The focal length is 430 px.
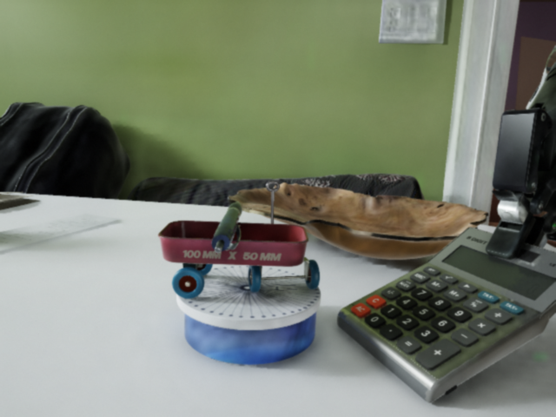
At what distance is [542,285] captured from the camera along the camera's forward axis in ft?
0.923

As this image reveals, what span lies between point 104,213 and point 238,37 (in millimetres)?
811

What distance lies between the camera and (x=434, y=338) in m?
0.268

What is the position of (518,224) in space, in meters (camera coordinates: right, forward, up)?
(0.180, 0.324, -0.012)

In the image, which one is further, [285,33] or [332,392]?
[285,33]

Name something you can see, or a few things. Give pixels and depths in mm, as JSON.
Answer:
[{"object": "pen", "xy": [233, 227], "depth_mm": 275}, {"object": "calculator", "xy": [483, 305], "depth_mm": 282}, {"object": "red toy wagon", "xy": [184, 240], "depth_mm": 276}]

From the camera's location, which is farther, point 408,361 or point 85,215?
point 85,215

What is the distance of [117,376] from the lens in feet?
0.830

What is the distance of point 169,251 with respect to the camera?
27.9 centimetres

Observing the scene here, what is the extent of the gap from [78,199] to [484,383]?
715 mm

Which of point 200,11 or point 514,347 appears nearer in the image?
point 514,347

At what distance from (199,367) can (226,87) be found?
114.8 centimetres

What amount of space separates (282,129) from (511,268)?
3.445 ft

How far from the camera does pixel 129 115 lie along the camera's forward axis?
1368 millimetres

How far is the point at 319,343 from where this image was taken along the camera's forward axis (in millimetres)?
301

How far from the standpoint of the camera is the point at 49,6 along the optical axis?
1.345 meters

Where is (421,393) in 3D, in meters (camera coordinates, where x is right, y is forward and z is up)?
(0.081, 0.244, -0.105)

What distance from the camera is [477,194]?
1.169 m
